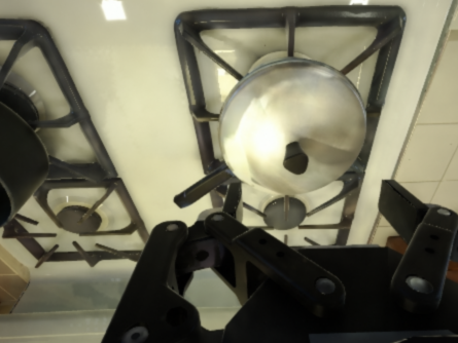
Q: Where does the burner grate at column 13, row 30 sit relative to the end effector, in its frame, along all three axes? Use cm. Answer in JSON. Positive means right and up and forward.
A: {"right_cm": -30.2, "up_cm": 11.1, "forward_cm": 17.1}
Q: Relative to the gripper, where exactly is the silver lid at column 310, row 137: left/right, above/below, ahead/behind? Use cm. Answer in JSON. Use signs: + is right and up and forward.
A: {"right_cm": 2.0, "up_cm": 0.7, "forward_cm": 10.0}
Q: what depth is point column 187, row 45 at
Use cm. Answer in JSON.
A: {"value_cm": 30.0}
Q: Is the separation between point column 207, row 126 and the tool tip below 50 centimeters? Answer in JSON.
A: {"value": true}
